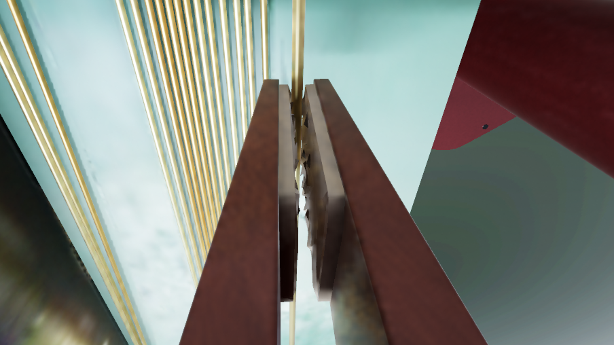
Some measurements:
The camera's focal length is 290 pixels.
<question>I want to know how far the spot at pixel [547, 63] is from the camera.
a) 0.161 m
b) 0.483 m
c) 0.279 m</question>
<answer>c) 0.279 m</answer>
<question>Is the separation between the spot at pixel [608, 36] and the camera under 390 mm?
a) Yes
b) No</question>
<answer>a) Yes</answer>
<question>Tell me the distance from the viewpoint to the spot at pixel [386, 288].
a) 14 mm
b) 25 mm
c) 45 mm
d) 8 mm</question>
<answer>b) 25 mm</answer>
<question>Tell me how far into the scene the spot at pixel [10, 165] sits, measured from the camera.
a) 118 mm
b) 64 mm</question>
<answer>a) 118 mm</answer>
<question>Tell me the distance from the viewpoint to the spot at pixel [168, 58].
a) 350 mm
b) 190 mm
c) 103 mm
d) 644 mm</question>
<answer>c) 103 mm</answer>
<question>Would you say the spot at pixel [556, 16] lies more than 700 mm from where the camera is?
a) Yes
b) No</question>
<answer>b) No</answer>
